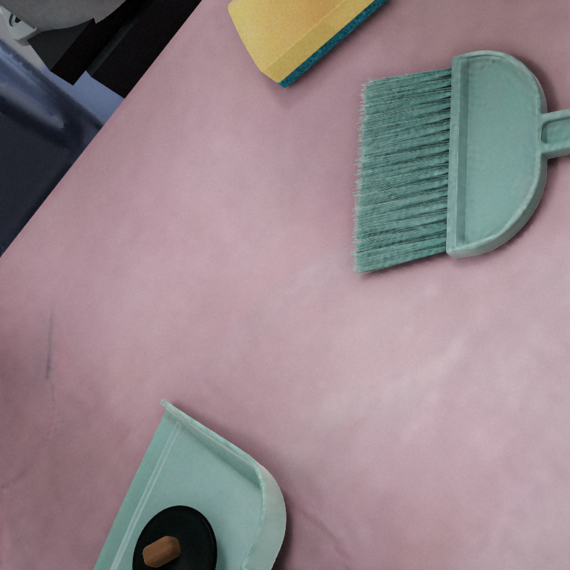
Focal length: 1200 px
<question>Straight-line distance, the point at 18,212 to the green brush at pixel 406,223? (Unit: millimetres) Digits only.</question>
<answer>529</answer>
<question>Straight-line distance, the point at 197,481 to the point at 30,37? (Unit: millimetres) Digits only.</question>
<answer>391</answer>
<question>Straight-line distance, the point at 220,441 to the point at 110,67? (Unit: millimetres) Digits only.</question>
<answer>344</answer>
<question>Straight-line distance, the point at 269,510 to the point at 119,14? (Unit: millimetres) Digits only.</question>
<answer>416</answer>
<question>Could you estimate how far the green brush at pixel 406,223 is from the camera? (Unit: millimetres) Digits only.</question>
<answer>664</answer>
<question>In this picture, how far from the camera is the point at 30,37? (Unit: millimetres) Digits only.</question>
<answer>905</answer>
<question>Tell me if the point at 197,481 is farther away than the point at 119,14. Return a boolean.</question>
<answer>false</answer>
<question>Give the depth of the point at 110,67 relative to the camera. (Unit: millimetres) Digits only.</question>
<answer>891</answer>
